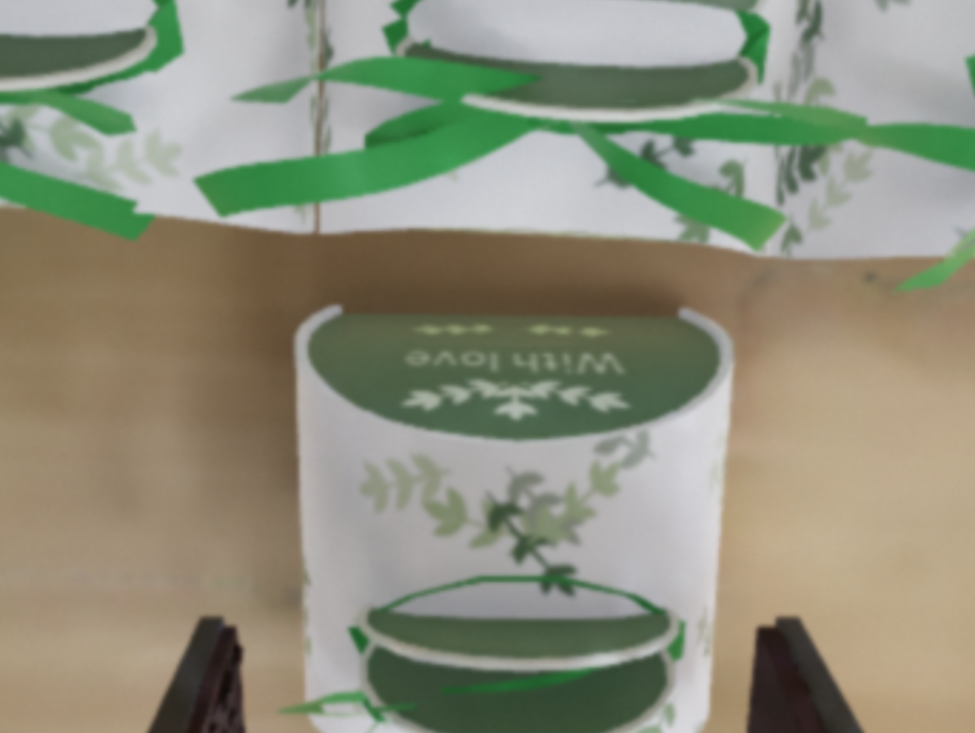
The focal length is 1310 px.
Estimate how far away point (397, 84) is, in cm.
14.5
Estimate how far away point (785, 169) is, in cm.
21.0
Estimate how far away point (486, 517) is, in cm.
18.5
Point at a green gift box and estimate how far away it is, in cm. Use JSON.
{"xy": [506, 483], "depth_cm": 18.5}
